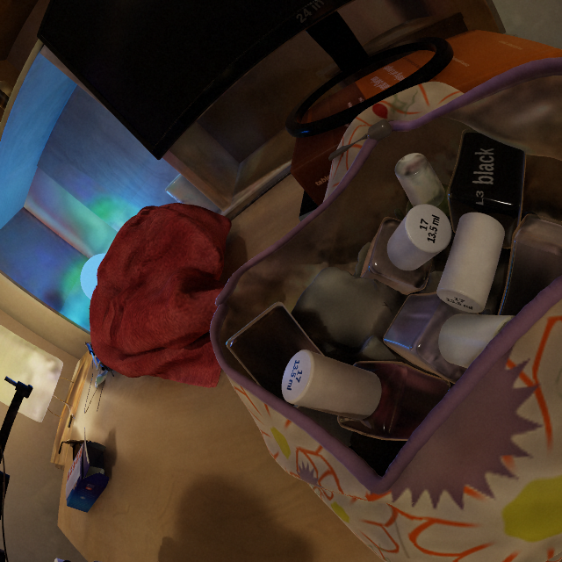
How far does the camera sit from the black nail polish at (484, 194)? about 6.4 cm
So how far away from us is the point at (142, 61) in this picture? about 22.0 cm
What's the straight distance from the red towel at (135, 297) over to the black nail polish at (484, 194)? about 31.4 cm
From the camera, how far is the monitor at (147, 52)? about 21.1 cm
